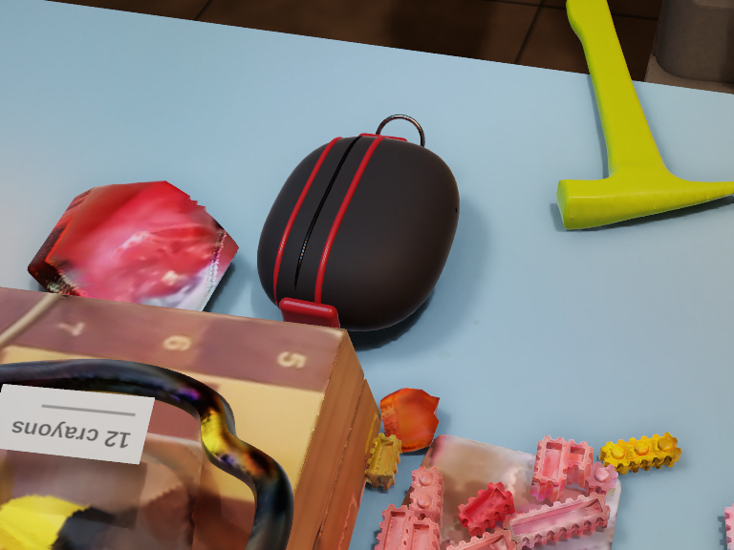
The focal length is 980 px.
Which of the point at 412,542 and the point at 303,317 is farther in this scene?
the point at 303,317

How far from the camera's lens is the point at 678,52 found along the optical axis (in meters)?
1.141

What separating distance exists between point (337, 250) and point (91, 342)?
83 mm

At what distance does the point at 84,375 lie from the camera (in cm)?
22.7

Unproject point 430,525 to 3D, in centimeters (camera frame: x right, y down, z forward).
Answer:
(1.8, 7.0, 27.5)

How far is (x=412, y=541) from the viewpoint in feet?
0.901

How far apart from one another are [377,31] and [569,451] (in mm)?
1507

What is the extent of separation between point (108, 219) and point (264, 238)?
7.0cm

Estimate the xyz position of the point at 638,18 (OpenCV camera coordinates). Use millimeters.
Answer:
(459, -433, 1661)

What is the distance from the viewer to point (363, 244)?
31.9 cm

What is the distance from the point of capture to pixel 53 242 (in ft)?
1.205

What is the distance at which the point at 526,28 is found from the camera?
1677 millimetres

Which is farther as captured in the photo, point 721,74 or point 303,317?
point 721,74

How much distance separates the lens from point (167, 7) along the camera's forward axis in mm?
1839

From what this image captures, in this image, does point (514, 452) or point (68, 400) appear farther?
point (514, 452)

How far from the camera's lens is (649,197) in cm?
35.2

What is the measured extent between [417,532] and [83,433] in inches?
4.16
